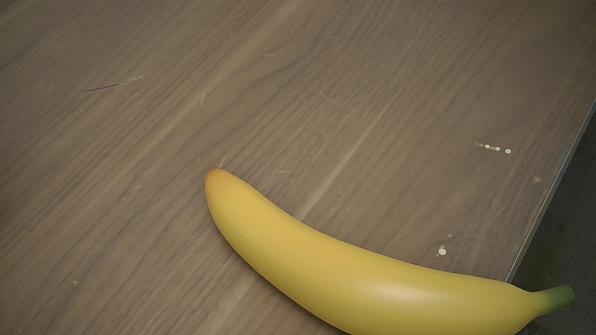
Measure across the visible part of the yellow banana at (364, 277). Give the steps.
Actual size ≈ 15.1 cm
Edge pixels: (218, 229), (520, 330)
Size in the image = √((520 − 218)² + (330 − 229)²) = 318 px
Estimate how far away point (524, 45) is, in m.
0.528
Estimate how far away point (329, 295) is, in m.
0.350
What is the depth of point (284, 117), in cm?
48.3
